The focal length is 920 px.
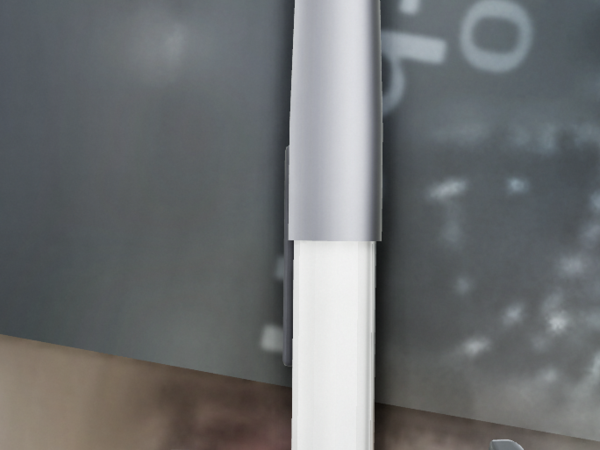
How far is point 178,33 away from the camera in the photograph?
0.122 m

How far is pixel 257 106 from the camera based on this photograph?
0.121 m

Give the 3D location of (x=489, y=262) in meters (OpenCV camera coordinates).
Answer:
(0.025, 0.005, 0.119)

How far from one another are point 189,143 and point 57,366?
3.4 cm

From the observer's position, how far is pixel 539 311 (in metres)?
0.119

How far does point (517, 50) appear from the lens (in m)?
0.119

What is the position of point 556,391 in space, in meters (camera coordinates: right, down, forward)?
(0.033, 0.022, 0.118)

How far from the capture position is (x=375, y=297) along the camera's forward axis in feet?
0.393

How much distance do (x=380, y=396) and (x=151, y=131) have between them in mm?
46

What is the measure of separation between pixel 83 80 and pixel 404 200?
1.77 inches

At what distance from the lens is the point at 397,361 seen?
0.120 metres

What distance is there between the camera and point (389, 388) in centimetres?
12.0

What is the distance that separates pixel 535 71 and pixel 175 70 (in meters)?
0.047

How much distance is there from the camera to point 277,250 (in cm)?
12.1

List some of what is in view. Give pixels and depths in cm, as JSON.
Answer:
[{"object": "white pen", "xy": [336, 407], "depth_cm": 11.0}]
